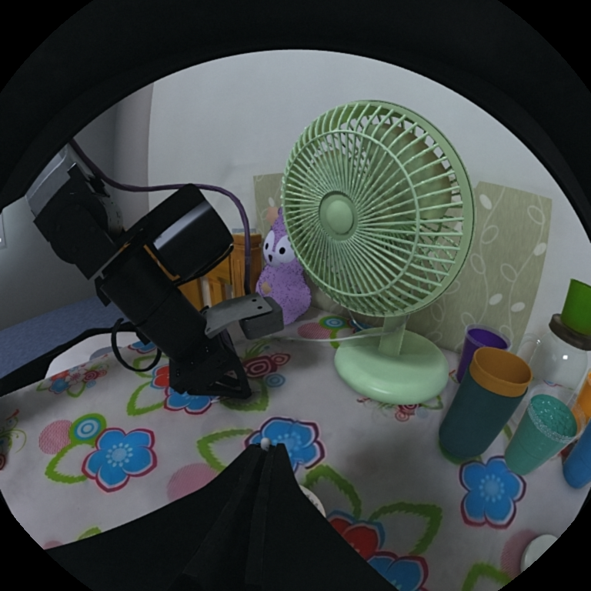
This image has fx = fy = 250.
The estimated depth of the dark teal cup near 481,410 from the camera is 0.16 m.
The estimated distance from the dark teal cup near 481,410 to the green desk fan near 318,202 is 0.24 m.
The distance from the spot at 409,522 to the spot at 148,349 is 0.44 m.
Of the green desk fan near 318,202 and the spot at 442,205, the more distant from the viewpoint is the green desk fan near 318,202.
